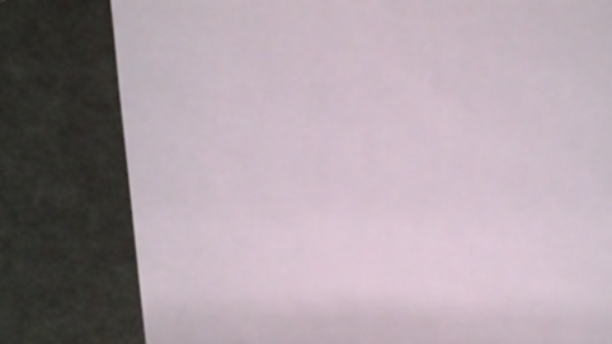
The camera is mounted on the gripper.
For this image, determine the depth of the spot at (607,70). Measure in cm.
About 25.0 cm.
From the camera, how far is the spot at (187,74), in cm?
About 25.8 cm.
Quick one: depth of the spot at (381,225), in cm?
About 26.6 cm.
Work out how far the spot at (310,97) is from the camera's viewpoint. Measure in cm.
About 25.7 cm.
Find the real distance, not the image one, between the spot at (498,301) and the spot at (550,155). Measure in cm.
About 3.8 cm.
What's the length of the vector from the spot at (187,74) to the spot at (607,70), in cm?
About 9.3 cm.
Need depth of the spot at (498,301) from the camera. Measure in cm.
About 27.0 cm.
